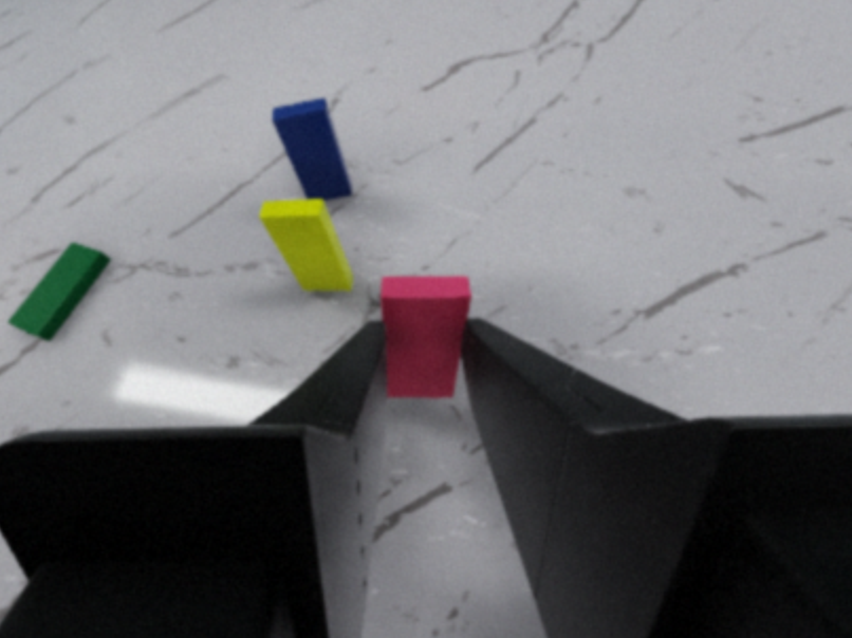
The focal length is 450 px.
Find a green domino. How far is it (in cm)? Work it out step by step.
Pixel: (34, 307)
Endpoints: (27, 333), (90, 249)
Apparent size = √((90 − 27)² + (333 − 249)²) = 105 px
True size ≈ 4.3 cm
Depth = focal length × true size / apparent size = 450 × 4.3 / 105 = 18.4 cm
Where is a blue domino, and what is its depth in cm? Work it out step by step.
Pixel: (316, 129)
Endpoints: (290, 158), (338, 143)
Apparent size = √((338 − 290)² + (158 − 143)²) = 50 px
True size ≈ 2.0 cm
Depth = focal length × true size / apparent size = 450 × 2.0 / 50 = 18.0 cm
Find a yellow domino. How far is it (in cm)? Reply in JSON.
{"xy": [320, 256], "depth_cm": 15.4}
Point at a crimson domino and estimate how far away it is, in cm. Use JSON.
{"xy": [428, 336], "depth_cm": 10.9}
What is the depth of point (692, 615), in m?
0.045
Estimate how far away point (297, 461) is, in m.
0.037
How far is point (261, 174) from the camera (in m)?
0.214
